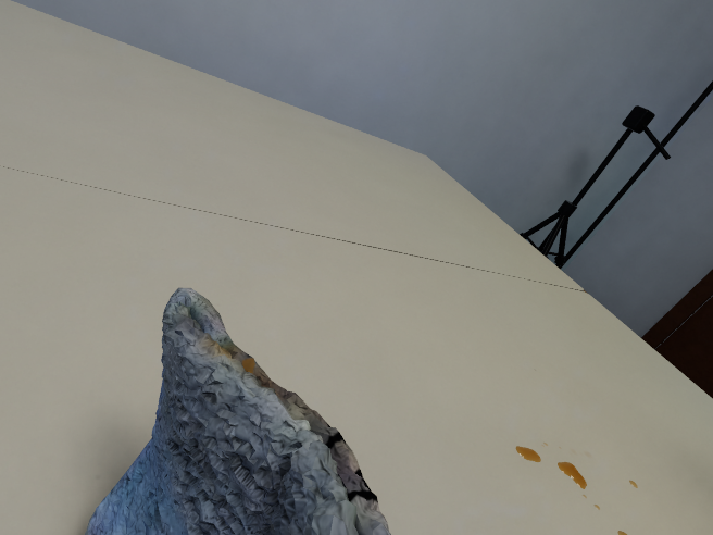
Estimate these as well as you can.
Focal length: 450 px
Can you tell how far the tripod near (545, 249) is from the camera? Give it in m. 1.936
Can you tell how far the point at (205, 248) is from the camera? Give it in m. 0.406
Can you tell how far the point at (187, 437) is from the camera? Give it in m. 0.131
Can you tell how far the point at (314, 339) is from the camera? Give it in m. 0.377
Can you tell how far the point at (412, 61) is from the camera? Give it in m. 1.519
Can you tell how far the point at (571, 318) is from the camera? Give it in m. 0.740
